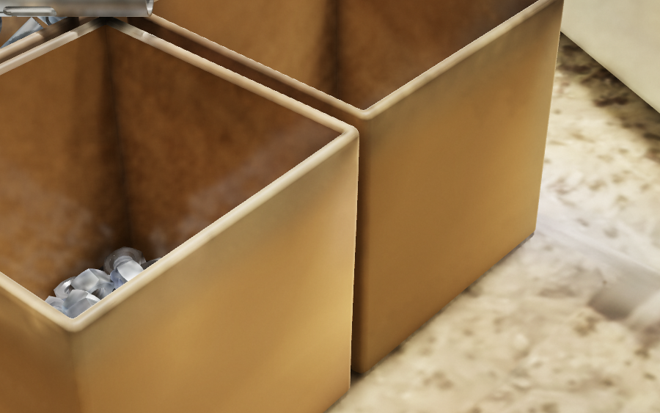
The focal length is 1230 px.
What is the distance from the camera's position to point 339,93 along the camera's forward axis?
53.8 centimetres

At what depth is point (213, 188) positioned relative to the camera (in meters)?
0.421

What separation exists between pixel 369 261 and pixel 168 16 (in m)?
0.115

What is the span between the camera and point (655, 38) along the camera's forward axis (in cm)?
55.4

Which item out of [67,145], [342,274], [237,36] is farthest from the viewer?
[237,36]

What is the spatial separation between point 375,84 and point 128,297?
234 mm

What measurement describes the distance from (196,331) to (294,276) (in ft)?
0.135

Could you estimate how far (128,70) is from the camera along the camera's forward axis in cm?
41.9

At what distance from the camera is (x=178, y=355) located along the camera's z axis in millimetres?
338

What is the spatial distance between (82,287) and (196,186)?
5.3cm

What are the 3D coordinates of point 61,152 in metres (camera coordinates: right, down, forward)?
(-0.092, -0.019, 0.425)

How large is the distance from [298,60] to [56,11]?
12.8 centimetres

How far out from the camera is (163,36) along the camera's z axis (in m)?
0.416

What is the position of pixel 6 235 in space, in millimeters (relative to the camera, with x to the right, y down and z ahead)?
(-111, 10, 421)

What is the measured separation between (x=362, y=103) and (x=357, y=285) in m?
0.139

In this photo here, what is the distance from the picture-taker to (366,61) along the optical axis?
1.697 ft

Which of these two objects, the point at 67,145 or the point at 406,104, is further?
the point at 67,145

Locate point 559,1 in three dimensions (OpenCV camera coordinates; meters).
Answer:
(0.081, -0.072, 0.434)

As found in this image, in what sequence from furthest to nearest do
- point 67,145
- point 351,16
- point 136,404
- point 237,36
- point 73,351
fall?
point 351,16
point 237,36
point 67,145
point 136,404
point 73,351

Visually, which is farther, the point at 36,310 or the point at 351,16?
the point at 351,16

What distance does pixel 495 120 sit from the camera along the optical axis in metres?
0.434

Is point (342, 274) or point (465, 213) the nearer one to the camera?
point (342, 274)

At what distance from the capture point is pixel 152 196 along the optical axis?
448mm
